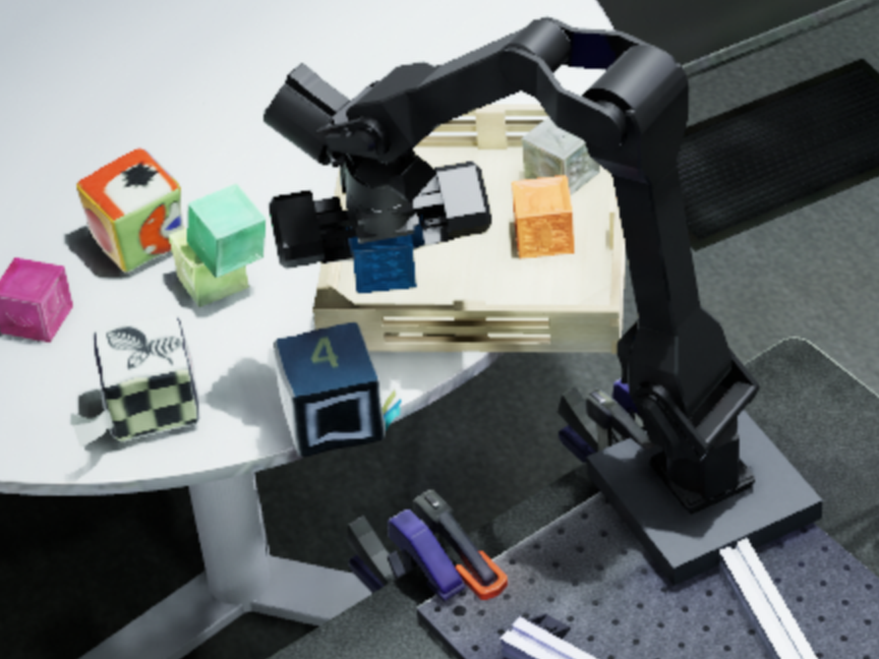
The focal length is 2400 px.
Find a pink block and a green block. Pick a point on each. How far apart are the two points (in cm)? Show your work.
Pink block: pixel (18, 309), depth ≈ 226.0 cm
Green block: pixel (238, 235), depth ≈ 223.3 cm
Gap across the image ≈ 22.1 cm
Depth gap = 226.0 - 223.3 = 2.7 cm
Distance = sqrt(gap across the image^2 + depth gap^2) = sqrt(22.1^2 + 2.7^2) = 22.3 cm
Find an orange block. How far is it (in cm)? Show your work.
Position in the image: (549, 205)
Edges: (539, 179), (547, 255)
Size in pixels = sqrt((547 - 539)^2 + (255 - 179)^2) = 76 px
Real size ≈ 7.3 cm
Depth = focal length * real size / size in pixels = 2400 * 7.3 / 76 = 230.5 cm
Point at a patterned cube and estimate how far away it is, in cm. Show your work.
Position in the image: (311, 392)
Edges: (325, 328), (351, 446)
Size in pixels = sqrt((351 - 325)^2 + (446 - 328)^2) = 121 px
Real size ≈ 10.7 cm
Depth = focal length * real size / size in pixels = 2400 * 10.7 / 121 = 212.2 cm
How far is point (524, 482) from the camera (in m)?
3.105
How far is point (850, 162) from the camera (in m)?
3.523
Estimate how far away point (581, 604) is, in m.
1.915
